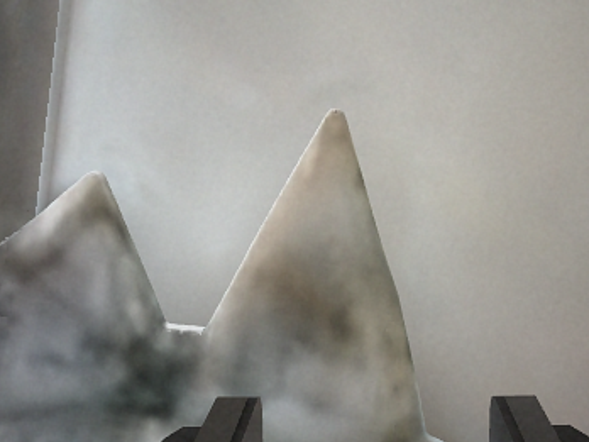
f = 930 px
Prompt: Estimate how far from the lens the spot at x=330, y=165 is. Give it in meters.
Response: 0.241m

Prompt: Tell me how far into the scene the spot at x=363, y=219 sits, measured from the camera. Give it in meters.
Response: 0.245m

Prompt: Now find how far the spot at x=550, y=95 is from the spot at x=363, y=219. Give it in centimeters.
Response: 5.8cm

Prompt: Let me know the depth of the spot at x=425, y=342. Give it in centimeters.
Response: 25.0cm

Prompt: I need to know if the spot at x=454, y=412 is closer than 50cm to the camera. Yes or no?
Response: yes

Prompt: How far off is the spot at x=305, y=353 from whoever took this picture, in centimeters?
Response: 24.8cm

